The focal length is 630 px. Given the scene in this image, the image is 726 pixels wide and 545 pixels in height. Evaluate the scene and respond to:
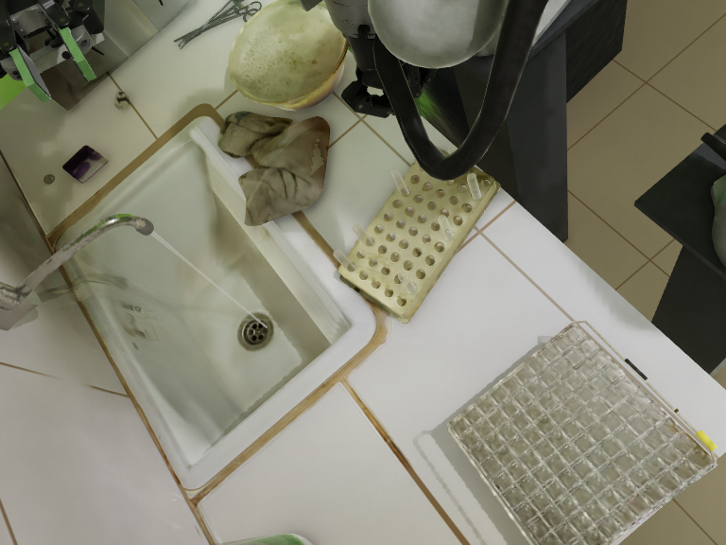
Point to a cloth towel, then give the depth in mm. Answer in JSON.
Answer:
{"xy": [242, 133], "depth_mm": 957}

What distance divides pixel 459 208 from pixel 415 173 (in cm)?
8.3

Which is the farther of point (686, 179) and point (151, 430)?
point (151, 430)

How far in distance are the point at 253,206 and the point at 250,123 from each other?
144 millimetres

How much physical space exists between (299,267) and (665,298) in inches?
24.74

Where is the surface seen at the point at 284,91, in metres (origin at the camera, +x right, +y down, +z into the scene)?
(-0.118, -0.271, 0.936)

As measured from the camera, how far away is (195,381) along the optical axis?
105.2 cm

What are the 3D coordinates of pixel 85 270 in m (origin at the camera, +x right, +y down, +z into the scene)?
(-0.453, -0.004, 1.022)

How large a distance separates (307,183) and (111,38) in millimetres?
485

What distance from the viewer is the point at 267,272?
3.882 feet

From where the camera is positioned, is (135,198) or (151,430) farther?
(135,198)

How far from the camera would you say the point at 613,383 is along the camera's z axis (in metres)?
0.634

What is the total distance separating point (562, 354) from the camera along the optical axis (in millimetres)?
661

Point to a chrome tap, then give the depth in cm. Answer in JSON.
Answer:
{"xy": [11, 300], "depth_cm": 71.5}

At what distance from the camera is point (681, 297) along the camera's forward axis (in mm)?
1003

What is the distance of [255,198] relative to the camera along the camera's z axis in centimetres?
90.2

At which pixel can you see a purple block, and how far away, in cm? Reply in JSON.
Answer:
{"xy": [94, 161], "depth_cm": 103.8}

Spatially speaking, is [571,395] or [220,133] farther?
[220,133]

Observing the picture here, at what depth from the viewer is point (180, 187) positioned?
1060 mm

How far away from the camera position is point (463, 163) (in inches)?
19.76
